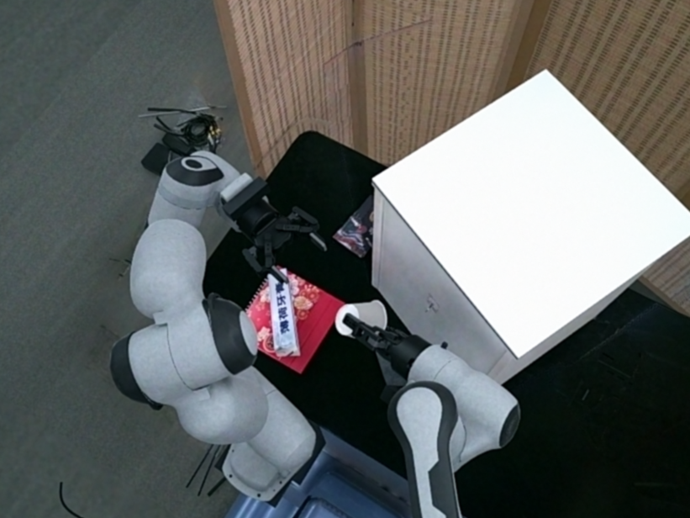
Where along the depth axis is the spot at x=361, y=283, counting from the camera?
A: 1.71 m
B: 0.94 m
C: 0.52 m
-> A
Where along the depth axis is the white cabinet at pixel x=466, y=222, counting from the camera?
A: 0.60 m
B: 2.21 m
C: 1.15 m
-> C
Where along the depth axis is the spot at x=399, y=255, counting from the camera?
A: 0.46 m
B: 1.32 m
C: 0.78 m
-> B
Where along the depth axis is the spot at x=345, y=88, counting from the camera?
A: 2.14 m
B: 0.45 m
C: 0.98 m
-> A
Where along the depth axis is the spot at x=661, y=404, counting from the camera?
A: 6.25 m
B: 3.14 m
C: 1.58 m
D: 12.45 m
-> C
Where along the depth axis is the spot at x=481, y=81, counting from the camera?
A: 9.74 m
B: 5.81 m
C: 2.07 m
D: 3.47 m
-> C
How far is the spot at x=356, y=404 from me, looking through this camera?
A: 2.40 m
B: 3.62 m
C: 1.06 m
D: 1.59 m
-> D
